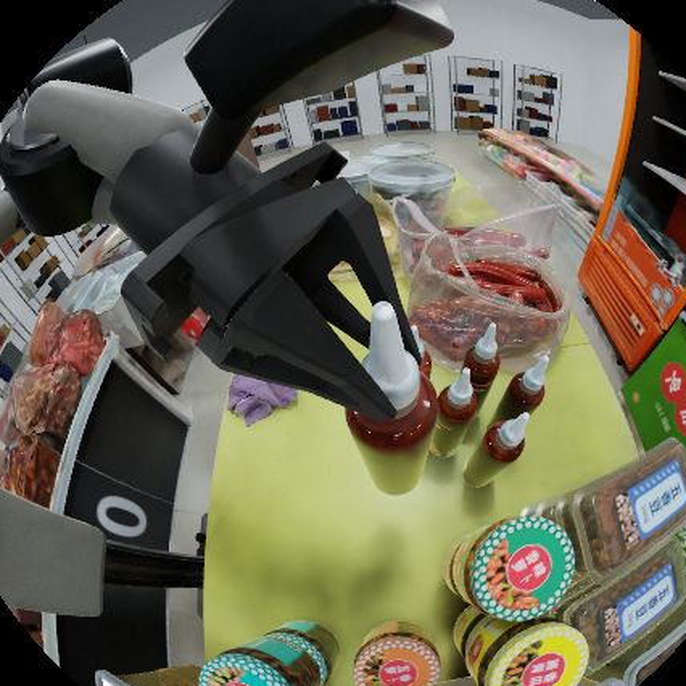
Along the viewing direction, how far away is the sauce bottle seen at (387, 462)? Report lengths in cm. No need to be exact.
15 centimetres.

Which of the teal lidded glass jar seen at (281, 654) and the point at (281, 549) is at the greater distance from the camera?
The point at (281, 549).

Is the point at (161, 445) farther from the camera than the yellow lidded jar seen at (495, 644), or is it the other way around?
The point at (161, 445).

